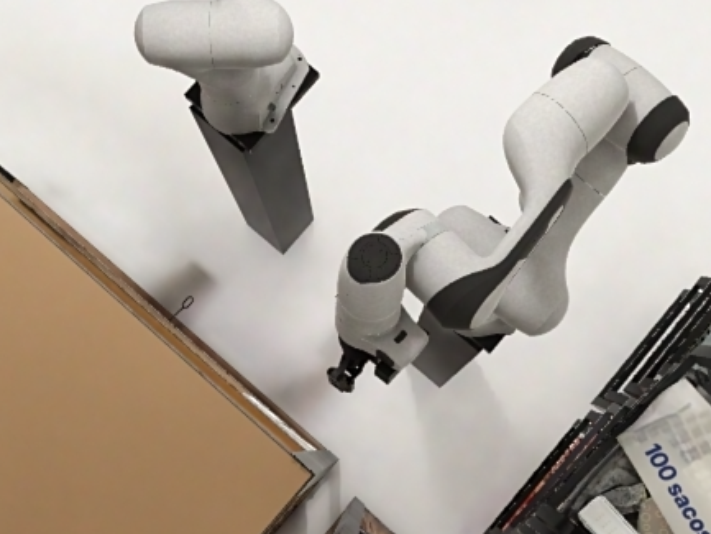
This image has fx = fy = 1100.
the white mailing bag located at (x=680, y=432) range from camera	1.8m
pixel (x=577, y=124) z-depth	1.5m
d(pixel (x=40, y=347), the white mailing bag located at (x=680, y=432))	1.1m
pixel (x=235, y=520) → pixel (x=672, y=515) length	0.8m
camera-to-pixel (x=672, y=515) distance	1.8m
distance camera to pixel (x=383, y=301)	1.4m
